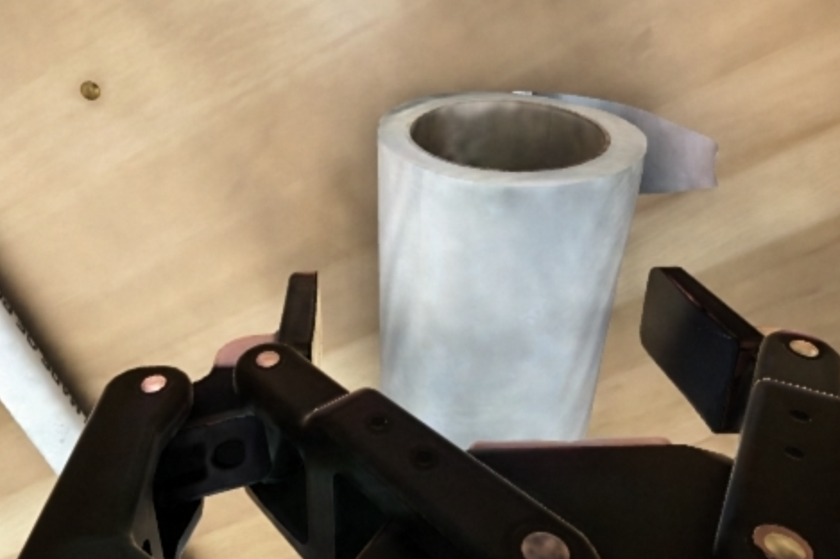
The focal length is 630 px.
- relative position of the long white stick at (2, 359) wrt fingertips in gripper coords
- You'd move 130 millimeters to the left, 24 millimeters down and 5 millimeters forward.
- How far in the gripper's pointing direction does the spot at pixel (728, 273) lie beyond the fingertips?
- 12 millimeters along the approach axis.
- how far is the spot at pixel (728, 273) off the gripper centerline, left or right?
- Probably 76 millimeters to the right.
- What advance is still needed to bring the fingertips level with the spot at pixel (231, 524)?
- 31 millimeters forward.
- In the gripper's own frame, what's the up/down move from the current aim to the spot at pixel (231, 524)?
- A correction of 111 millimeters down.
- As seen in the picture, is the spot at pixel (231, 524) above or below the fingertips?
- In the picture, the spot at pixel (231, 524) is below the fingertips.
